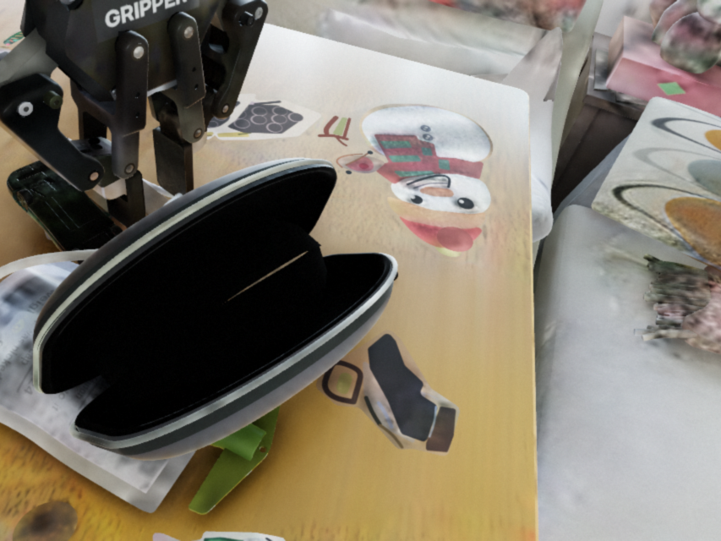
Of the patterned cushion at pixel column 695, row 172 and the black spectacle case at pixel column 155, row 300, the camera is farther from the patterned cushion.
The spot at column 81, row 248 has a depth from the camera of 11.2in.
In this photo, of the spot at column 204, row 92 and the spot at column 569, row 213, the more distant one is the spot at column 569, row 213.
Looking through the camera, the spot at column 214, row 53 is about 11.3in away.
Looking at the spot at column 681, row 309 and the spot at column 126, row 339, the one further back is the spot at column 681, row 309.
